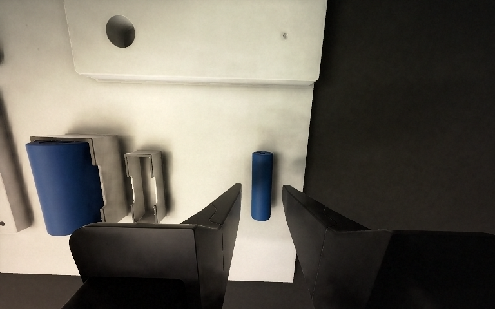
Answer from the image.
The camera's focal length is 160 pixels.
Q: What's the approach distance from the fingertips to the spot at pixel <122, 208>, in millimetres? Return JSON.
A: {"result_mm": 11}
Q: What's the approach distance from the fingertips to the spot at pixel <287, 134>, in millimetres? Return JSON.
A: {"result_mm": 21}
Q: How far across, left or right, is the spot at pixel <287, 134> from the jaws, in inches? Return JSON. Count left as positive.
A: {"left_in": -0.8}
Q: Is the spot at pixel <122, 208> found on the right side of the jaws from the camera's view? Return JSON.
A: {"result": false}
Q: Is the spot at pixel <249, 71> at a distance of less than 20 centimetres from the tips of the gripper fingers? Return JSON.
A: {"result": true}
